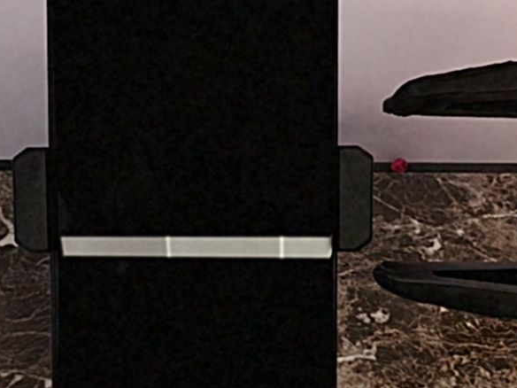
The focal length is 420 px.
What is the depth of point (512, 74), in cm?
9.5
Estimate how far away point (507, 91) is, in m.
0.096
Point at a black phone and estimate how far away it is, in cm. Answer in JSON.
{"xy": [249, 37], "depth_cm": 10.2}
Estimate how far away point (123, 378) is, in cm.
10.5
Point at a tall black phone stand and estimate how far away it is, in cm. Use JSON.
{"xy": [354, 176], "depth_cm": 9.9}
